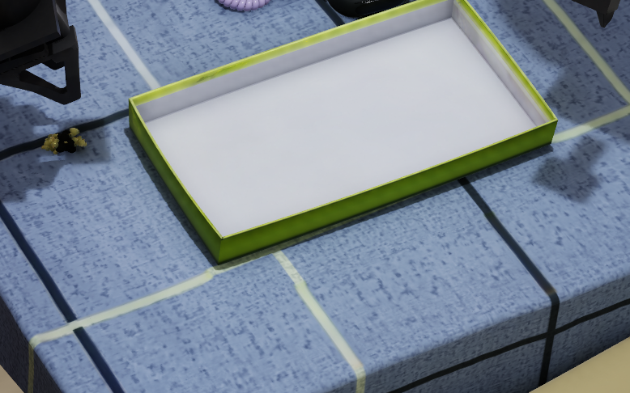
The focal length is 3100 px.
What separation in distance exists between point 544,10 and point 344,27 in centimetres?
17.3

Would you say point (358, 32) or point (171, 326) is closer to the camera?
point (171, 326)

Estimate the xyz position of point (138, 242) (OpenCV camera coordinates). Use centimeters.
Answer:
(-12.8, 3.4, 224.9)

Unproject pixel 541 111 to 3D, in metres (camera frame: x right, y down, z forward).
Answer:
(0.170, -0.064, 2.329)

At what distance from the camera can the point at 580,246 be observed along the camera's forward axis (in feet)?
7.44

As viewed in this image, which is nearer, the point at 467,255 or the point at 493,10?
the point at 467,255

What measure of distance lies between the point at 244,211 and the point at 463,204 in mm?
162

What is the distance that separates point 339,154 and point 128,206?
166mm

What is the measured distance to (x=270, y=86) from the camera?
2361 mm

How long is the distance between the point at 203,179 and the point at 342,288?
0.14 m

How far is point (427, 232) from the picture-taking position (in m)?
2.27

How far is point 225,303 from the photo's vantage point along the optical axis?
7.261ft

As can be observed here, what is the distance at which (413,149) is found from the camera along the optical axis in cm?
232.4

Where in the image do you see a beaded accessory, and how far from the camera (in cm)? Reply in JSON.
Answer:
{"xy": [56, 146], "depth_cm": 229.8}

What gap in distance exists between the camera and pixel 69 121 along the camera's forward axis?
2.33 m

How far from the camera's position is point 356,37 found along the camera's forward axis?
7.813 feet

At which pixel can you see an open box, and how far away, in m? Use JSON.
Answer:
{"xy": [395, 128], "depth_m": 2.338}

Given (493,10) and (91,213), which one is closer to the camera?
(91,213)

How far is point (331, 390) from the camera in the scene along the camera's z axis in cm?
217.1
